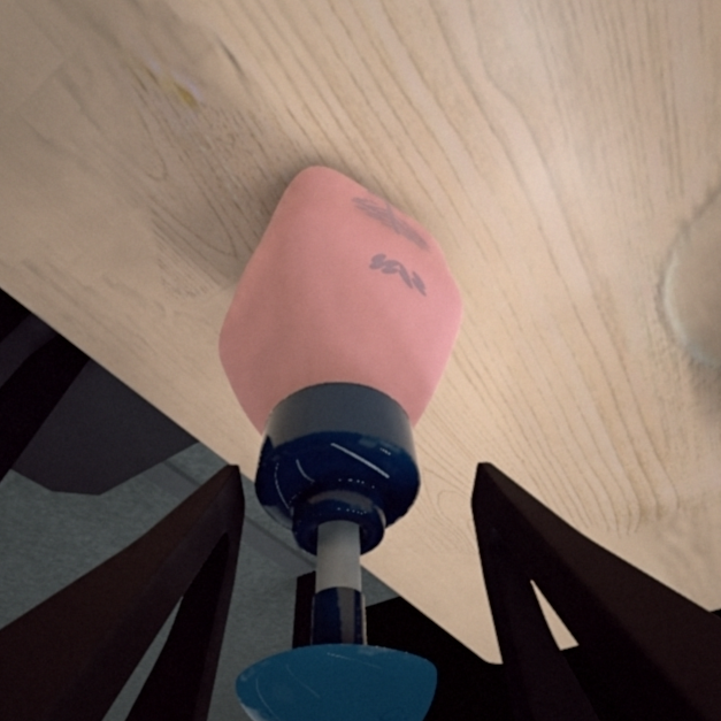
depth to the spot at pixel (376, 150): 17.7 cm.
the pink pump bottle at pixel (331, 322) depth: 10.9 cm.
camera depth of the spot at pixel (577, 319): 22.9 cm.
camera-to-spot at pixel (55, 480) distance: 84.9 cm.
estimated depth of the spot at pixel (478, 534): 10.3 cm.
viewer distance to the spot at pixel (275, 713): 6.5 cm.
viewer distance to the spot at pixel (482, 38): 15.6 cm.
